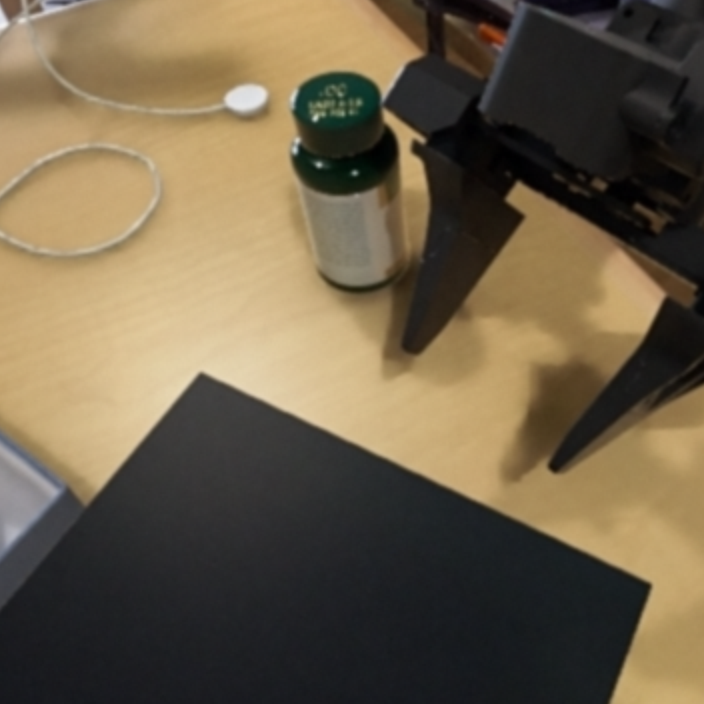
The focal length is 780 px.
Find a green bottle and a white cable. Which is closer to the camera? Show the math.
Green bottle: pixel (373, 231), depth ≈ 37.5 cm
White cable: pixel (253, 103), depth ≈ 50.5 cm
Depths: 37.5 < 50.5
Closer to the camera: green bottle
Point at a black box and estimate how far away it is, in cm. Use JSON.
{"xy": [383, 621], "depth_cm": 20.0}
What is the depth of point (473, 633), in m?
0.198
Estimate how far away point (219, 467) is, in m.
0.229
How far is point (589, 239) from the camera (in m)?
0.429
